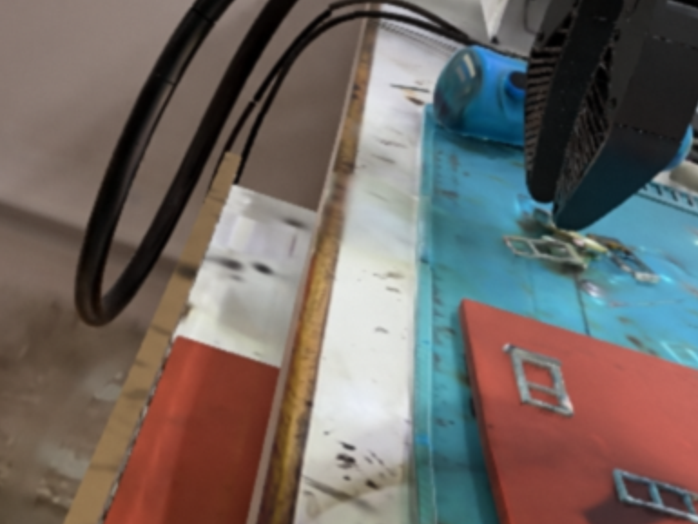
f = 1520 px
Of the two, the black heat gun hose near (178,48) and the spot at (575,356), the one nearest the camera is the spot at (575,356).
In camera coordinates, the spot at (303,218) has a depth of 641 mm.
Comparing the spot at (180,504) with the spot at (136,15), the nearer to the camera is the spot at (180,504).
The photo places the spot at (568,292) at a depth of 527 mm.
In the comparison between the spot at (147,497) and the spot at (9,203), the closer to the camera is the spot at (147,497).
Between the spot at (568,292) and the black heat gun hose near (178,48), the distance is 313 mm.
